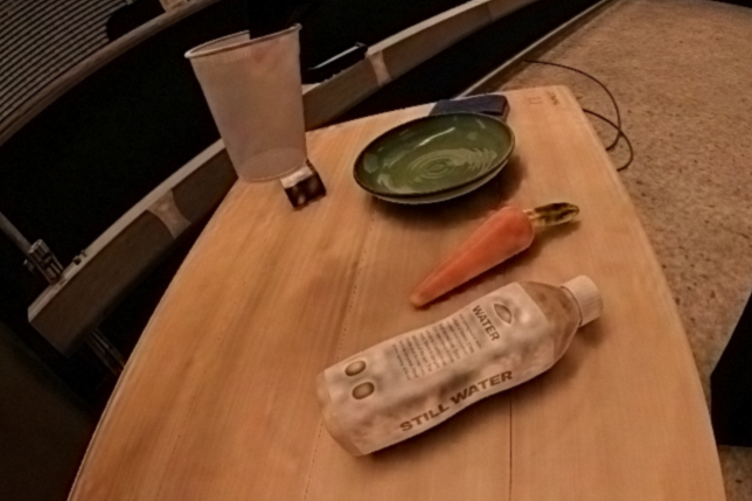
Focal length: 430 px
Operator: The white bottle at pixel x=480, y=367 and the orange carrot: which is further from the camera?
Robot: the orange carrot
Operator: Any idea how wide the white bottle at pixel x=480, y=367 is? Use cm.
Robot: around 6.2 cm
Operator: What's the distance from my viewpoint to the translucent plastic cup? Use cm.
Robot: around 29.9 cm
